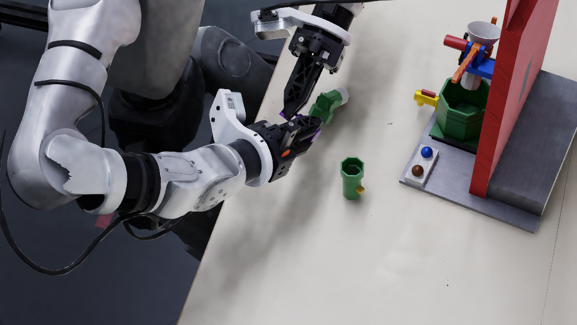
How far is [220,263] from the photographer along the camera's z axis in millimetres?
1202

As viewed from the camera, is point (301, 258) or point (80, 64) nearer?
point (80, 64)

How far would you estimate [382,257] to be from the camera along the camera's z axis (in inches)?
47.11

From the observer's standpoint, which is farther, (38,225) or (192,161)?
(38,225)

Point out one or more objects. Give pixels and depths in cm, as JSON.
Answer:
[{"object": "tap", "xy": [417, 97], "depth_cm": 127.9}, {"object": "wall", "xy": [520, 175], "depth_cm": 120.7}, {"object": "beam", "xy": [455, 79], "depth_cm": 111.5}, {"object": "pipe bend", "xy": [320, 110], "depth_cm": 128.1}, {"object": "pin", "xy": [453, 43], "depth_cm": 118.3}]

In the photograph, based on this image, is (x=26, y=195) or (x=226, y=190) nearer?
(x=26, y=195)

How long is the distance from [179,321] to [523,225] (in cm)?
42.2

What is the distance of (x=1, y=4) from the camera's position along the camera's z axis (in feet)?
7.611

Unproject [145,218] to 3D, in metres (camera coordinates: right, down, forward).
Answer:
(-0.196, 0.077, 1.384)

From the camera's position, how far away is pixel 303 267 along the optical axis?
1.193 meters

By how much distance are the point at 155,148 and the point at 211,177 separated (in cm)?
35.8

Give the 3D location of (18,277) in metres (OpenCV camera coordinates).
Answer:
(-0.554, 0.237, 2.074)

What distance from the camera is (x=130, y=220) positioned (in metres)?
1.414

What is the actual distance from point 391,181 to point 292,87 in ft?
0.590

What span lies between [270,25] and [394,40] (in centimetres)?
24.3

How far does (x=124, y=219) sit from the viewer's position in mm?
1018

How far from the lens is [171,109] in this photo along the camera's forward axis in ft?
4.483

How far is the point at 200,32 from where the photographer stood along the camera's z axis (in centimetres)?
147.9
